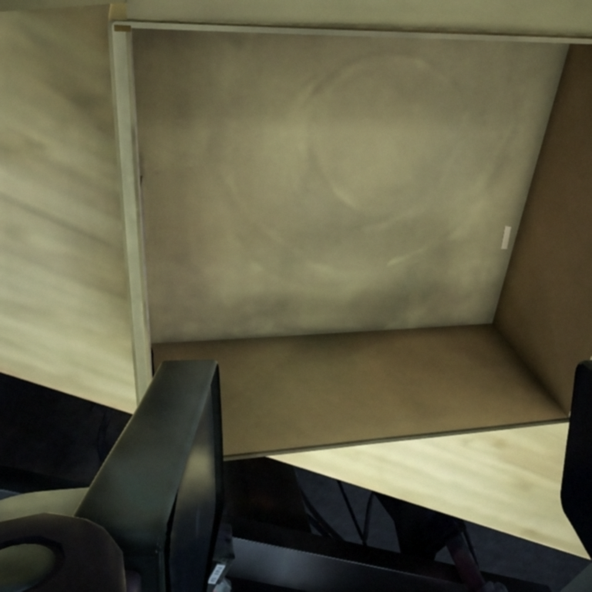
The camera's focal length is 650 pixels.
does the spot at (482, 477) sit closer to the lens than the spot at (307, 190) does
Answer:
No
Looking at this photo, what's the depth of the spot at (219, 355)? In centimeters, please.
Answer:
28.1
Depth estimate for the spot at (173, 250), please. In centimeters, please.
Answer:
26.3
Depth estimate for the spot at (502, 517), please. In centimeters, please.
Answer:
41.2
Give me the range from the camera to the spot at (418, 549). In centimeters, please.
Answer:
65.7
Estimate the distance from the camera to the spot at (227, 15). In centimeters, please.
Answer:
15.8
